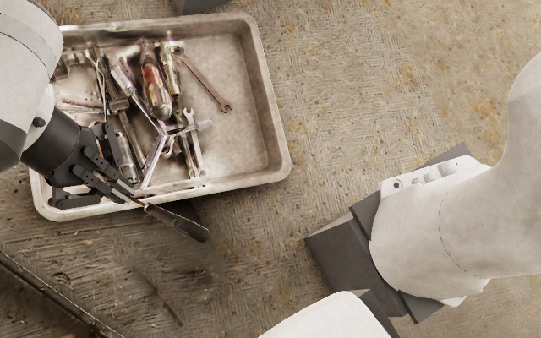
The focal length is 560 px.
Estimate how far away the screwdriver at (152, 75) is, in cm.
92.9
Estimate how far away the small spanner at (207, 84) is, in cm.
92.8
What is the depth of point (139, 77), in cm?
89.3
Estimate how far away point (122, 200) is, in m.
0.742
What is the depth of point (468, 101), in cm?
105.1
